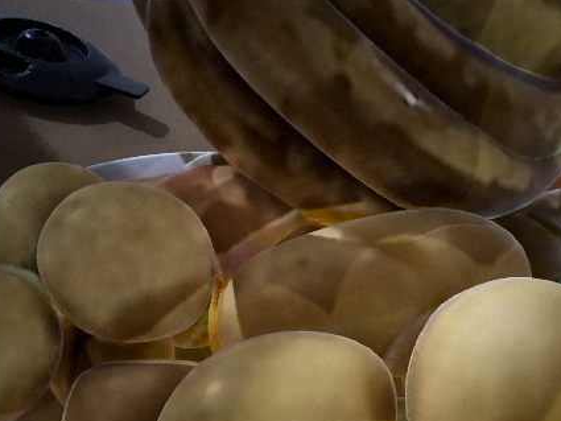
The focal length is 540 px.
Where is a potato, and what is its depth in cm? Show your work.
Pixel: (107, 255)
Endpoints: (37, 262), (214, 262)
Size in pixels = 214 − 37 = 177 px
Actual size ≈ 3.9 cm
Depth = focal length × actual size ÷ size in pixels = 540 × 3.9 ÷ 177 = 11.9 cm
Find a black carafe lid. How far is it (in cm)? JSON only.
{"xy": [48, 56], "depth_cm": 28.9}
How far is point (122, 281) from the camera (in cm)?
11.6
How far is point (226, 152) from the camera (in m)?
0.150
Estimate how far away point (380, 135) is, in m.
0.127
